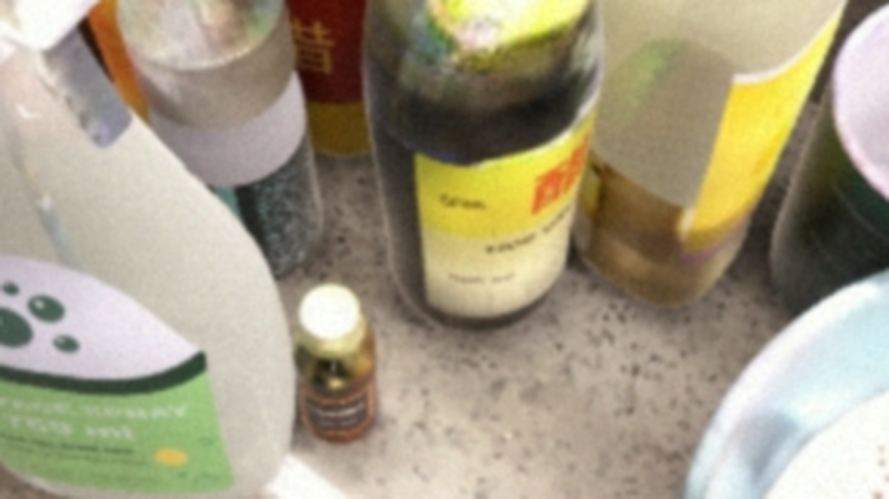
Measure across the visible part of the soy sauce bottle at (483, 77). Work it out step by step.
Physical span ~ 6.6 cm
Opposite edges: (362, 77), (602, 77)
Span in pixels = 602 - 362 = 240 px
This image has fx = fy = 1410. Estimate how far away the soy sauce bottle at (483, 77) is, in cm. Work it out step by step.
Depth = focal length * physical span / span in pixels = 1410 * 6.6 / 240 = 38.8 cm
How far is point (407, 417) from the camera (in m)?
0.484
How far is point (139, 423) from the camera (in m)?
0.400
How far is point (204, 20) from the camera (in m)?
0.405
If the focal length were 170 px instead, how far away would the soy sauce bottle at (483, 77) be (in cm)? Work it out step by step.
Depth = focal length * physical span / span in pixels = 170 * 6.6 / 240 = 4.7 cm
